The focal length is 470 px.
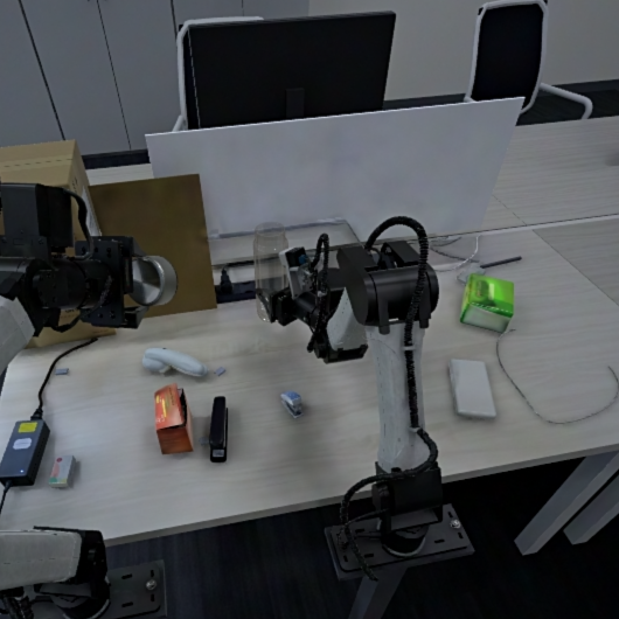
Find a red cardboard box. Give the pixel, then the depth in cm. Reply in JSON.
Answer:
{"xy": [167, 409], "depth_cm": 76.7}

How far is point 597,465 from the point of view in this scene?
112.2cm

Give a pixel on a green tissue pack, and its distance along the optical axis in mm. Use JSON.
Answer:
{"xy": [485, 292], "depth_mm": 1123}

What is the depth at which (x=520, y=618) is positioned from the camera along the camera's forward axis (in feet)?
4.079

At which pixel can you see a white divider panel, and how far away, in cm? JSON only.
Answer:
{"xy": [459, 155], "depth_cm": 114.1}

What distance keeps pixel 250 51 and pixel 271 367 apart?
2.826ft

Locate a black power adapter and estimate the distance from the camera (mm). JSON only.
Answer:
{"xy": [19, 447], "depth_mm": 737}

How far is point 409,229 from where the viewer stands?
1.217m

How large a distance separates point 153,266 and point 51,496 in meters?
0.433

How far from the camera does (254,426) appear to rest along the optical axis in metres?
0.849

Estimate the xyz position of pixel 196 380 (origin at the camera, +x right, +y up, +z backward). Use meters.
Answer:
(-0.244, -0.158, -0.938)

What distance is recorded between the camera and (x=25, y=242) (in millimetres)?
456

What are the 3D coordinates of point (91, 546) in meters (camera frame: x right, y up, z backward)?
(-0.273, -0.295, -0.506)

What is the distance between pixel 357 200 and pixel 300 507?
69.3 cm

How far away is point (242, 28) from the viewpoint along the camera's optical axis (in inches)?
51.98

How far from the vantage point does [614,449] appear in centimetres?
88.1

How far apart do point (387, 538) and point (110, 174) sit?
157.2cm

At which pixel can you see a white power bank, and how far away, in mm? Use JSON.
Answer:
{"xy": [471, 404], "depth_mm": 905}

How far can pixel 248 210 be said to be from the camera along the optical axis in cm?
106.1

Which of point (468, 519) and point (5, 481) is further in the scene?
point (468, 519)
